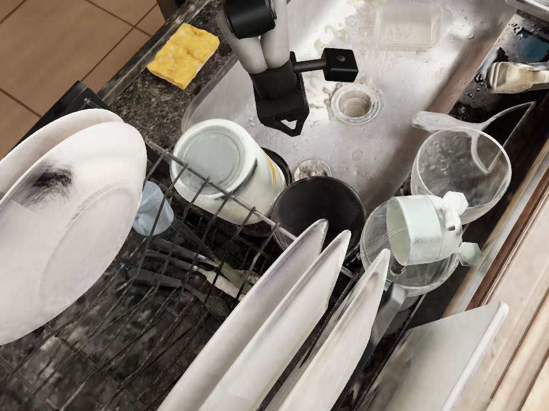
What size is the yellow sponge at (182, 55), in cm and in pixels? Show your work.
Actual span ≈ 10.7 cm
Edges: (164, 79), (204, 29)
Apparent span = √((204 - 164)² + (79 - 29)²) = 64 px
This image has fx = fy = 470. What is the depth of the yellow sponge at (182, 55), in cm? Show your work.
Distance = focal length × actual span / apparent span = 470 × 10.7 / 64 = 78.6 cm
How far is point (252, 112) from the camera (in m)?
0.862
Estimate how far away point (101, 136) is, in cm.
34.9
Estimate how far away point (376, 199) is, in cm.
78.3
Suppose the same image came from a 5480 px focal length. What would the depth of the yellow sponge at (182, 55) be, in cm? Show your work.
Distance = focal length × actual span / apparent span = 5480 × 10.7 / 64 = 916.2 cm
